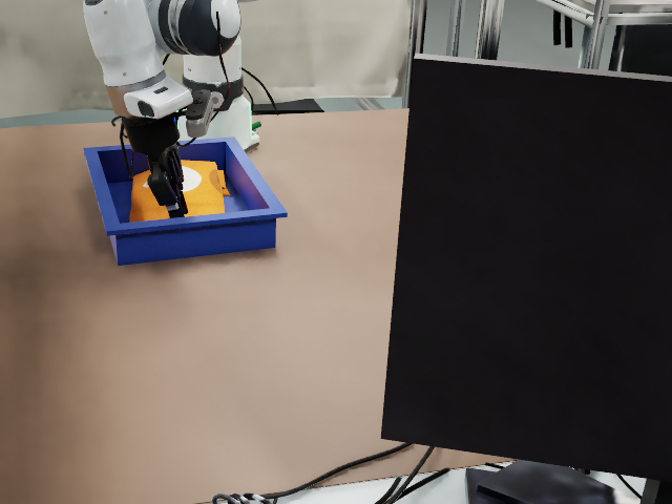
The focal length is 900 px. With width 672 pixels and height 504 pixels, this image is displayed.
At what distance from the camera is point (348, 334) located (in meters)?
1.23

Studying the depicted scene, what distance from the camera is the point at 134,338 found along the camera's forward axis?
1200 mm

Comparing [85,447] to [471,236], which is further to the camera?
[85,447]

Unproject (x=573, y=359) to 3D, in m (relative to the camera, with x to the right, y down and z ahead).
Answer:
(0.186, 0.084, 0.706)

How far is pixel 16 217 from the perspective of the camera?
150.7 centimetres

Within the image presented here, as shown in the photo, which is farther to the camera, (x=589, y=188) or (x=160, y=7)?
(x=160, y=7)

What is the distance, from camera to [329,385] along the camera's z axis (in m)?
1.13

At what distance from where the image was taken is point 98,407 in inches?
41.93

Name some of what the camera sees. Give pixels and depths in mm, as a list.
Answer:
- tub [238,225]: 1412 mm

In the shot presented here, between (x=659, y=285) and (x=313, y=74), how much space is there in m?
2.10

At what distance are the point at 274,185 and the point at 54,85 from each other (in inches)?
43.35

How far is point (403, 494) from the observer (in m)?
0.94

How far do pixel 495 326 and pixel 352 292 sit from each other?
64.0 cm

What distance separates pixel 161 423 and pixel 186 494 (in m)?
0.12

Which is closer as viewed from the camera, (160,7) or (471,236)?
(471,236)

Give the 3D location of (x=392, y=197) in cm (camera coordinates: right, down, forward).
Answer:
(10.3, -9.9, 165.2)

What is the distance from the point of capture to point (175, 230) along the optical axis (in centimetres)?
138.0

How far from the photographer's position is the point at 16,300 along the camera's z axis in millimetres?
1271
